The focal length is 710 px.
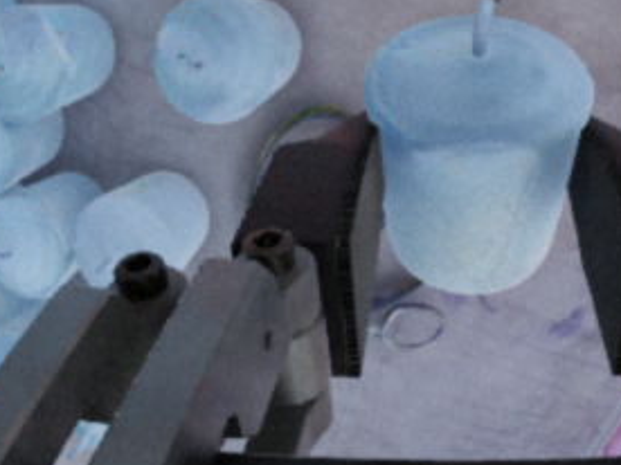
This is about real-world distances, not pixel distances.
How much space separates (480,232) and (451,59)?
2.9 cm

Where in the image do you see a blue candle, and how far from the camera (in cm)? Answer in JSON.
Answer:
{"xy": [498, 126], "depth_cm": 10.2}

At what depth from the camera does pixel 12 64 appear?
206 mm

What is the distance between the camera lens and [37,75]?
20.9 centimetres

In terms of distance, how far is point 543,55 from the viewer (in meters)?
0.111

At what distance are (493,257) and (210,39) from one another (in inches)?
4.29

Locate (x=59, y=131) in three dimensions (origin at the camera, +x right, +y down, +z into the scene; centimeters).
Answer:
(-9.5, -3.8, 25.6)

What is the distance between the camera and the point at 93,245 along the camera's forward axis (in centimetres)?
22.3

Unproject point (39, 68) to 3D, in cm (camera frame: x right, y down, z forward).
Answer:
(-8.6, -5.1, 20.8)

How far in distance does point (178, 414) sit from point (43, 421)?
12 millimetres

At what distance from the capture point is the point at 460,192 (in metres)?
0.107

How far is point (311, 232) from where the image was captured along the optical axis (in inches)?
3.12

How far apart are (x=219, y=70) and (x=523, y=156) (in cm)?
11.3

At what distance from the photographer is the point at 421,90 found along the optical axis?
0.354ft

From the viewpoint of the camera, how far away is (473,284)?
0.127 meters
